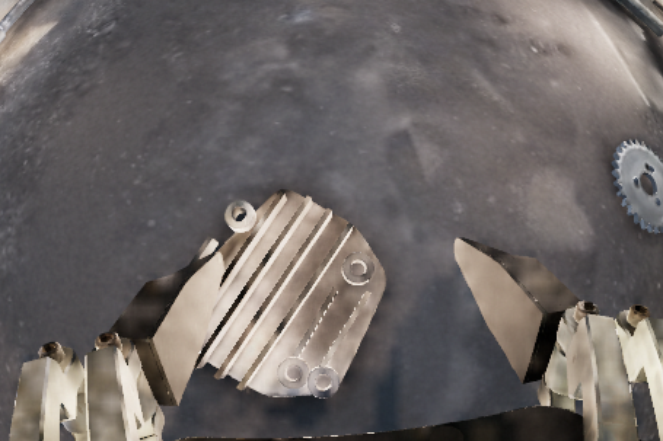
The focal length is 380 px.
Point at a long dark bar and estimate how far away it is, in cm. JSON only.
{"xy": [654, 24], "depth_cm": 19.7}
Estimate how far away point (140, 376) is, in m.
0.069
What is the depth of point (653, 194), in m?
0.171
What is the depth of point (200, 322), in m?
0.103
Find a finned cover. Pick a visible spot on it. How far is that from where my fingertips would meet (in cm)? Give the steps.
Where the fingertips would meet: at (338, 245), depth: about 13.5 cm
Finned cover: at (315, 300), depth: about 15.6 cm
Ahead = object depth - fingertip depth = 15.6 - 13.5 = 2.1 cm
Right of the fingertips: about -0.8 cm
Down from the fingertips: about 2.3 cm
Total distance = sqrt(ahead^2 + right^2 + down^2) = sqrt(2.1^2 + (-0.8)^2 + 2.3^2) = 3.2 cm
